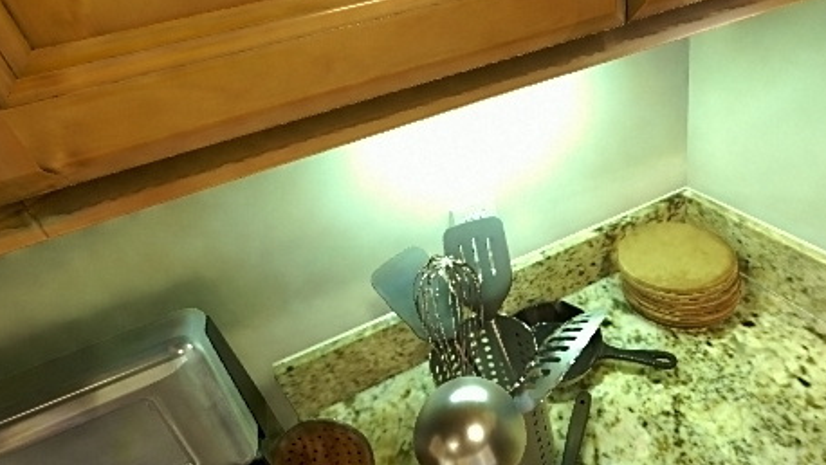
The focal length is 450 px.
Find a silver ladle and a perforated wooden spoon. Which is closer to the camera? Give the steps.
Silver ladle: pixel (455, 455), depth ≈ 33.1 cm
Perforated wooden spoon: pixel (321, 455), depth ≈ 36.9 cm
Depths: 33.1 < 36.9
Answer: silver ladle
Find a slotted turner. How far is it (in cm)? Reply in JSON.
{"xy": [496, 233], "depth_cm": 51.7}
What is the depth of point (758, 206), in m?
0.710
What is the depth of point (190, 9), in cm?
20.1
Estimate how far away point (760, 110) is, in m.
0.649
